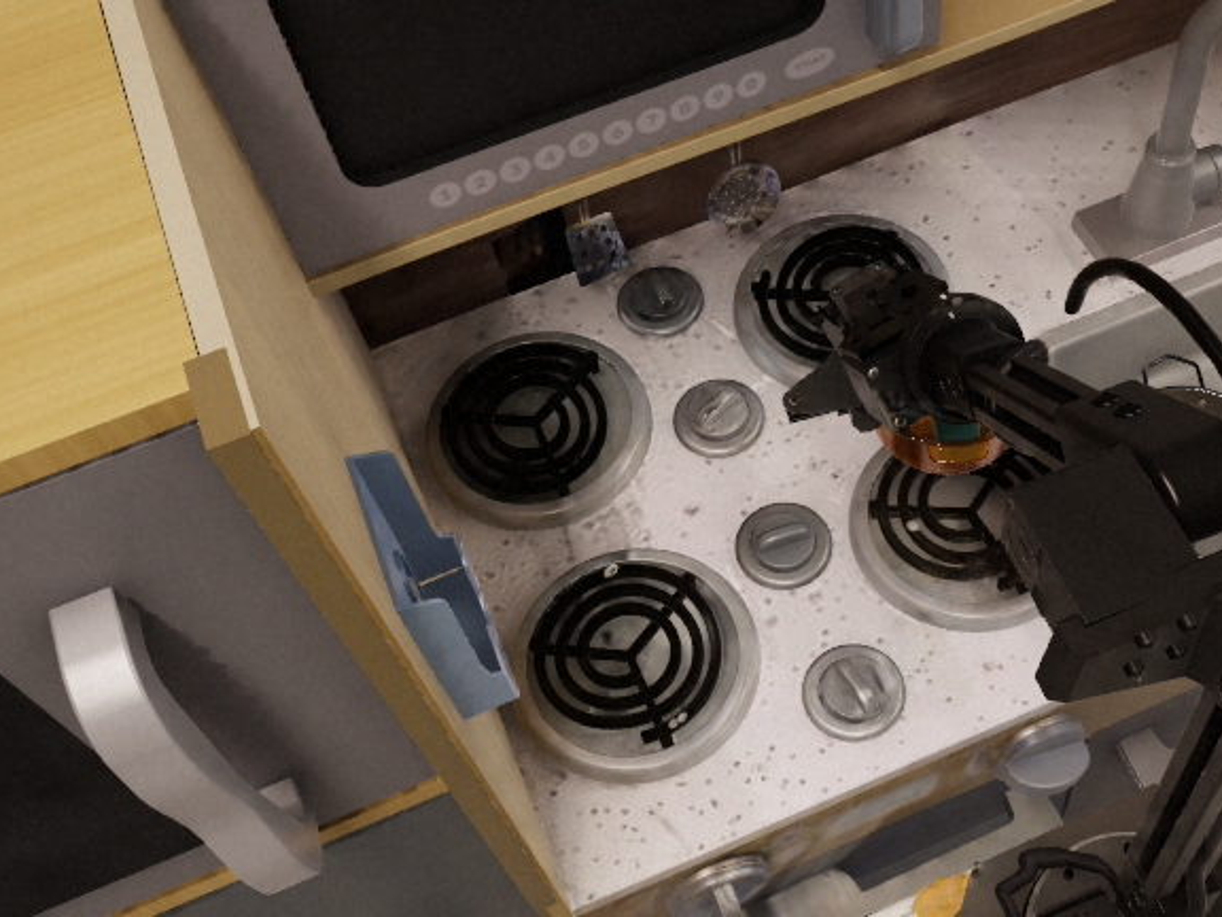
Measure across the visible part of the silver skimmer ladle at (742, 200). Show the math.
Actual span ~ 4.6 cm
Edge pixels: (729, 233), (758, 161)
Span in the image = sqrt((758 - 729)**2 + (233 - 161)**2) = 78 px
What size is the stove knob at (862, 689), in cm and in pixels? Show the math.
Actual span ~ 3.6 cm
Edge pixels: (821, 689), (890, 689)
Span in the image = 890 - 821 = 69 px
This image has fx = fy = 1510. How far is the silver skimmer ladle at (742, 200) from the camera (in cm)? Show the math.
Distance from the camera = focal length * actual span / span in the image = 1510 * 4.6 / 78 = 89.1 cm
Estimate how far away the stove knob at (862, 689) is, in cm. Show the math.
Distance from the camera = focal length * actual span / span in the image = 1510 * 3.6 / 69 = 78.8 cm
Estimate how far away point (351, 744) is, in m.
0.555
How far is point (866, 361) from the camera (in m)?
0.570
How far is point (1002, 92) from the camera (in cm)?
99.9
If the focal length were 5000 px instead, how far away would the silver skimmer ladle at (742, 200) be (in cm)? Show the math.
Distance from the camera = focal length * actual span / span in the image = 5000 * 4.6 / 78 = 294.9 cm
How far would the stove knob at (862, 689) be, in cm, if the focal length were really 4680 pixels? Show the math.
Distance from the camera = focal length * actual span / span in the image = 4680 * 3.6 / 69 = 244.2 cm
